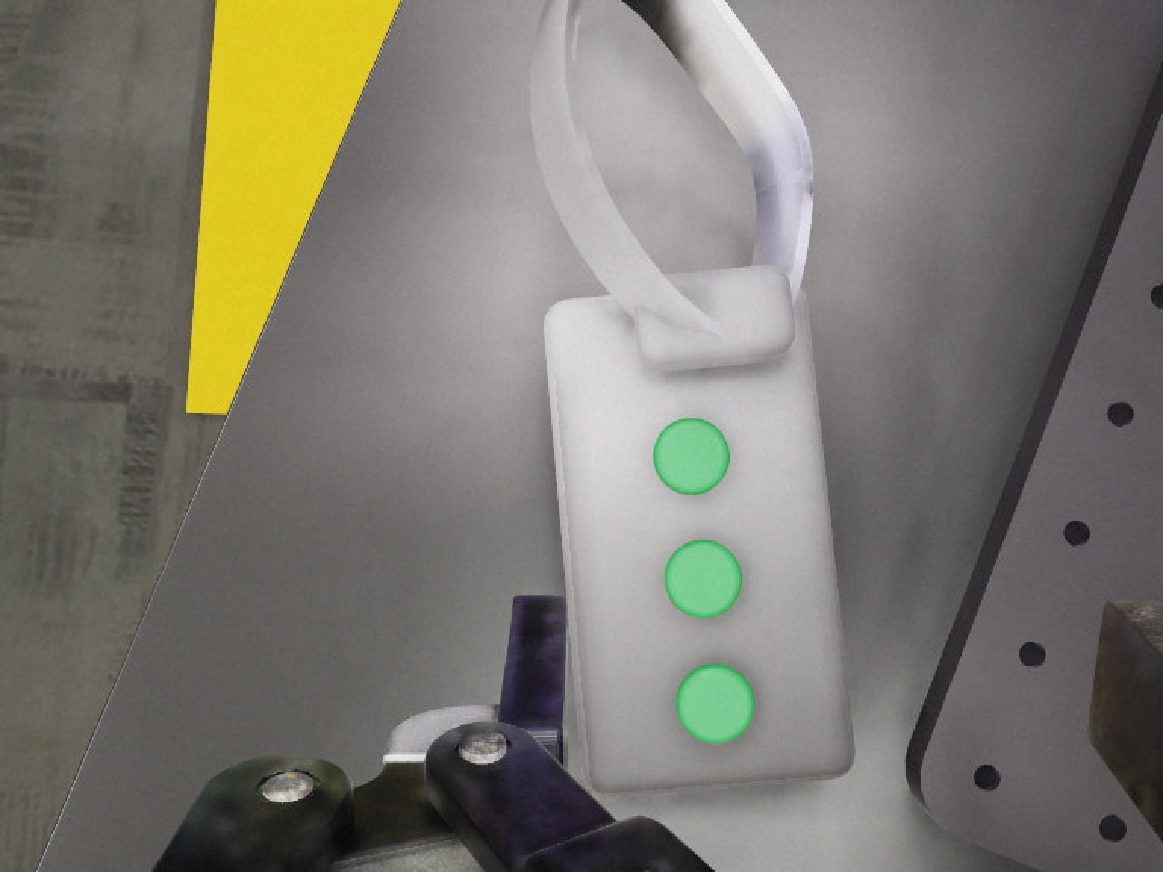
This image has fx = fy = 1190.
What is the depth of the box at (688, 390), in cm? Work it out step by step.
True size ≈ 4.9 cm
Edges: (549, 401), (816, 381)
Size in pixels = √((816 - 549)² + (401 - 381)²) = 268 px
Distance = focal length × true size / size in pixels = 1190 × 4.9 / 268 = 21.8 cm
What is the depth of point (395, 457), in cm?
25.3
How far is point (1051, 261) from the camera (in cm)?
25.2
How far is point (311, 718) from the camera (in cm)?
24.9
